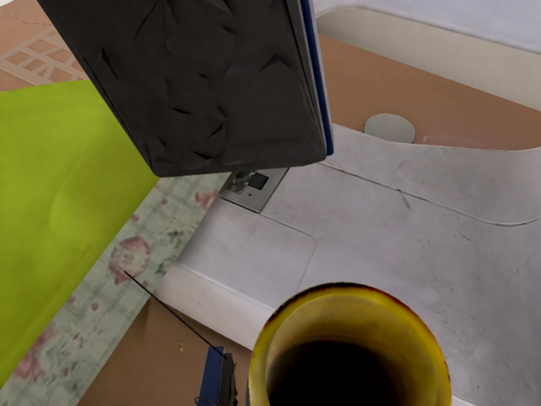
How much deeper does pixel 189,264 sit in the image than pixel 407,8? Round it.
Close to 5 inches.
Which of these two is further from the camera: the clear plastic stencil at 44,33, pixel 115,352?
The clear plastic stencil at 44,33 is farther.
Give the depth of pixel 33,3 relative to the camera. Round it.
Somewhere near 22 inches.
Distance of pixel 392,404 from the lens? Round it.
I'd estimate 3 inches.
